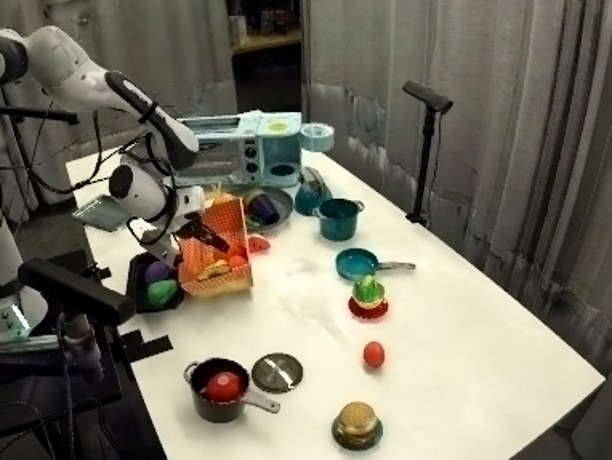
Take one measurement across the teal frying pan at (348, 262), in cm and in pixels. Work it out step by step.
True span ≈ 21.3 cm
Edges: (335, 265), (414, 265)
Apparent span = 414 − 335 = 79 px
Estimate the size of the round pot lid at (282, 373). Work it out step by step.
True span ≈ 10.8 cm
Edges: (251, 373), (302, 373)
Apparent span = 302 − 251 = 51 px
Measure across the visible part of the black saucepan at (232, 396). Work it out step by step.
True span ≈ 12.1 cm
Edges: (225, 359), (237, 418)
Apparent span = √((237 − 225)² + (418 − 359)²) = 60 px
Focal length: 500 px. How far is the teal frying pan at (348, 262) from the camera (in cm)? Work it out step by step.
Distance from the camera = focal length × true span / apparent span = 500 × 21.3 / 79 = 134.8 cm
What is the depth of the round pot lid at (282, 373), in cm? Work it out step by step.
Distance from the camera = focal length × true span / apparent span = 500 × 10.8 / 51 = 105.9 cm
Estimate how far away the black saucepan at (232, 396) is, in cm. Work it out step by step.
Distance from the camera = focal length × true span / apparent span = 500 × 12.1 / 60 = 100.8 cm
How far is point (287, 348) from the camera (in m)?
1.108
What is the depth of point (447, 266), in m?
1.278
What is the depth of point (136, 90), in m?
0.931
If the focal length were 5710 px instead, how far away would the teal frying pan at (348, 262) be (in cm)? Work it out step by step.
Distance from the camera = focal length × true span / apparent span = 5710 × 21.3 / 79 = 1539.5 cm
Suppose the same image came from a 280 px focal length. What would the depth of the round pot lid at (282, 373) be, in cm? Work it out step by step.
Distance from the camera = focal length × true span / apparent span = 280 × 10.8 / 51 = 59.3 cm
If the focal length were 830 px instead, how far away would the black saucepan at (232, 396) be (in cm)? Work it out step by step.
Distance from the camera = focal length × true span / apparent span = 830 × 12.1 / 60 = 167.4 cm
